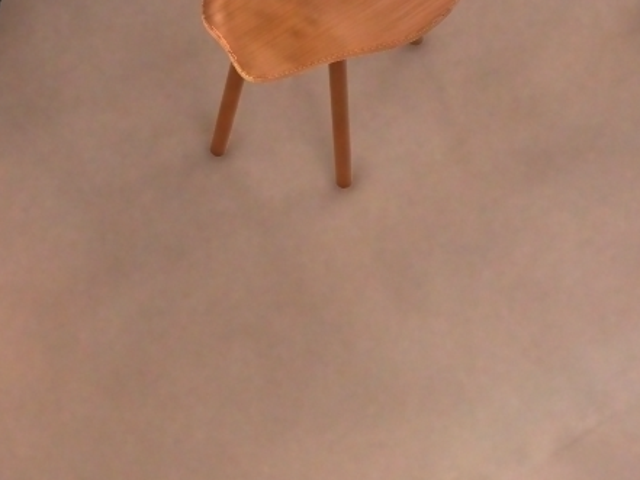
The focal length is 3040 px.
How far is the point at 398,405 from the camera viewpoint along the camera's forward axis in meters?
3.575

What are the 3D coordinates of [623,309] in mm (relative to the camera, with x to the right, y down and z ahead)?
(358, 82, 3601)

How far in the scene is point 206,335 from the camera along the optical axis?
3.600 meters

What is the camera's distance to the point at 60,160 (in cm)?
365.7

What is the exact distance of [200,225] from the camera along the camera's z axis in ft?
11.923

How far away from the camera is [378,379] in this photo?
3583mm

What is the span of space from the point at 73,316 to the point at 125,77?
303 millimetres

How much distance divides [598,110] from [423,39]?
0.228 metres

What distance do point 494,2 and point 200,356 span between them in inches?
22.17

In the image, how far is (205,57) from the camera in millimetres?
3688

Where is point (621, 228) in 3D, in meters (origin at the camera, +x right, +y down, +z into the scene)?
(0.359, -0.014, 3.626)

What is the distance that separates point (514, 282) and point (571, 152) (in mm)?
174

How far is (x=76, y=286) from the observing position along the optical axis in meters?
3.617

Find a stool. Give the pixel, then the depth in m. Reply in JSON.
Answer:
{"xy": [276, 21], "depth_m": 3.204}

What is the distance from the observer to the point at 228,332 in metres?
3.600
